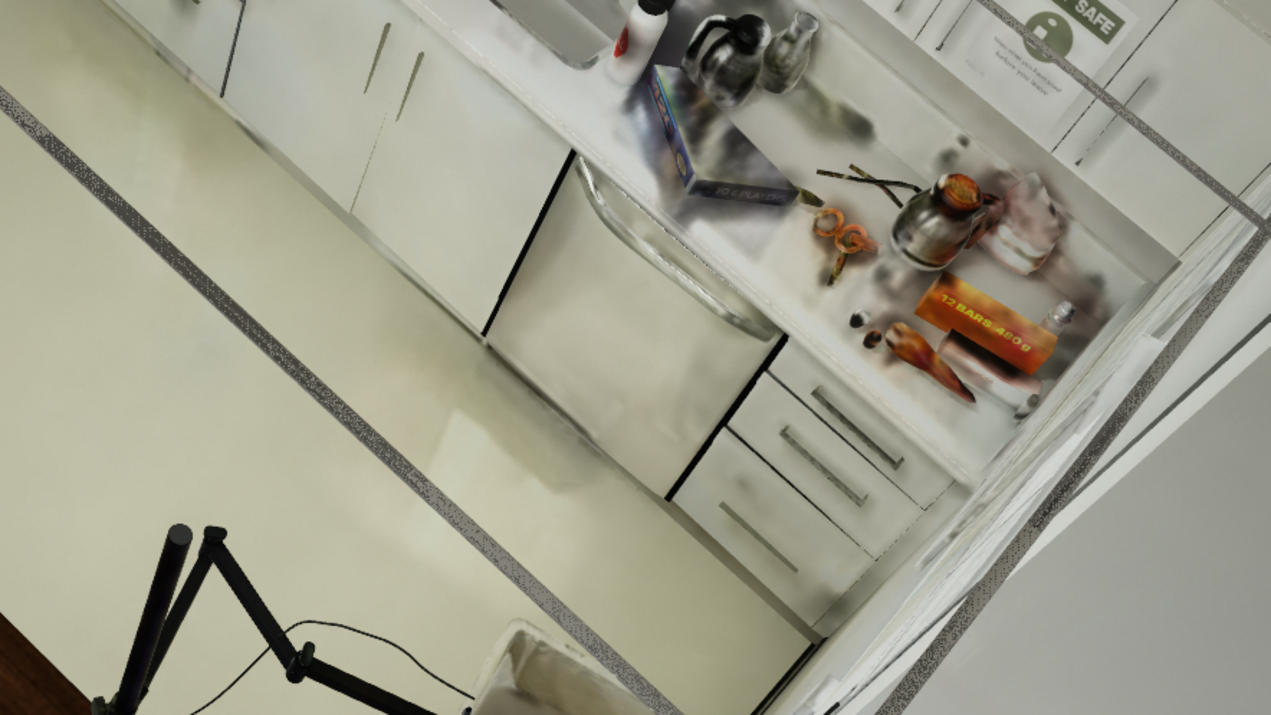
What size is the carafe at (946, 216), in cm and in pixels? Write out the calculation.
True size: about 21.9 cm
Edges: (903, 261), (977, 186)
Size in pixels = sqrt((977 - 903)^2 + (261 - 186)^2) = 105 px
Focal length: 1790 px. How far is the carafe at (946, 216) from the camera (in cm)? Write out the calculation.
Depth = focal length * true size / size in pixels = 1790 * 21.9 / 105 = 373.3 cm
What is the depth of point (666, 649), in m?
4.084
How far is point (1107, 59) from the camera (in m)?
3.205
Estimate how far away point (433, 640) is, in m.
3.910
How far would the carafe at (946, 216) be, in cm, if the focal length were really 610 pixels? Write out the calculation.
Depth = focal length * true size / size in pixels = 610 * 21.9 / 105 = 127.2 cm
